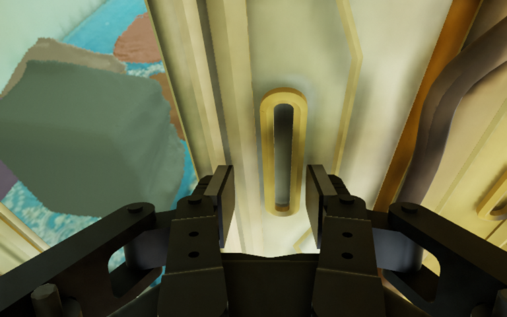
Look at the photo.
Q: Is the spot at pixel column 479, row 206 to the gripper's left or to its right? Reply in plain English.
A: To reach the spot at pixel column 479, row 206, the hand has to go right.
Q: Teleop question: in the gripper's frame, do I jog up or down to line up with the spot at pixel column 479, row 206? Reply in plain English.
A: To aim directly at the spot at pixel column 479, row 206, the end effector must shift, in its own frame, down.
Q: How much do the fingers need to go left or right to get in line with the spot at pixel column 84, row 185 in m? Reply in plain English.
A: In the left-right direction, the spot at pixel column 84, row 185 is displaced from the claw by 0.093 m to the left.
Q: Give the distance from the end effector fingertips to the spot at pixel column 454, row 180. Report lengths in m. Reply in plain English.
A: The distance separating the spot at pixel column 454, row 180 from the fingertips is 0.090 m.
